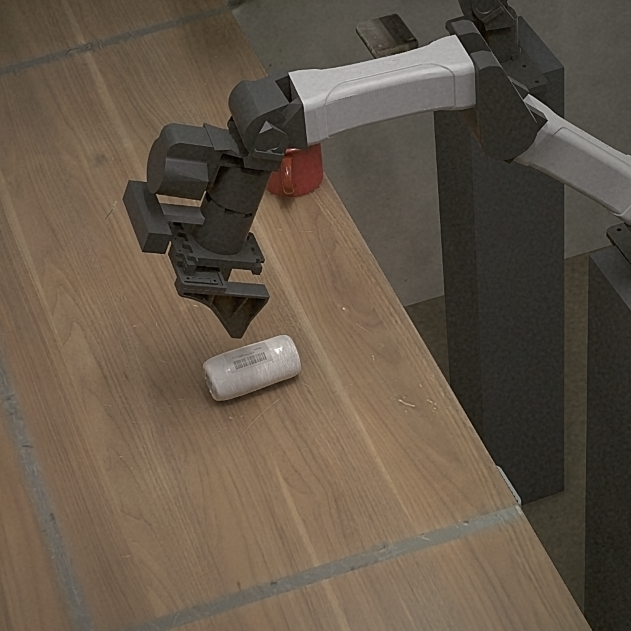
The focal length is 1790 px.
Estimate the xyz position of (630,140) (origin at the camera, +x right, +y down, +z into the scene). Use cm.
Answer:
(58.1, -32.3, 330.3)

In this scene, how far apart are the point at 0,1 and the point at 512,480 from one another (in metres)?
1.12

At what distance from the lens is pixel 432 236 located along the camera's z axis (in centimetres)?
329.7

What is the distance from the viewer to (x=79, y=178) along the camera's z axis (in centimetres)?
234.2

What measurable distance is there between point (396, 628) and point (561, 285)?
40.80 inches

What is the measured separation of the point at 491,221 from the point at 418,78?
786 millimetres

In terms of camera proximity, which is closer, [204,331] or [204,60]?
[204,331]

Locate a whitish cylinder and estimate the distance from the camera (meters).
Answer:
(255, 376), 1.990 meters

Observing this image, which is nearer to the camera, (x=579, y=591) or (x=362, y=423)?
(x=362, y=423)

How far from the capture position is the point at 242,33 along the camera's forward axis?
2554 millimetres

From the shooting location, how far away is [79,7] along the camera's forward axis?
8.676ft

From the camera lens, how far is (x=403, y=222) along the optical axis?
325.4 centimetres

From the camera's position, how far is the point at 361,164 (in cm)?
314.1

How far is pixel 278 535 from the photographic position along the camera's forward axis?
186.4 centimetres

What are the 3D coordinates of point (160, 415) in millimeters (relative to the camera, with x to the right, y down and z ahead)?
(-174, 112, 2009)

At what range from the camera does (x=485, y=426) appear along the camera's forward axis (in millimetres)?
2837

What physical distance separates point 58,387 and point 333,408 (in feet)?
1.05

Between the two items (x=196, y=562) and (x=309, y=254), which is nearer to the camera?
(x=196, y=562)
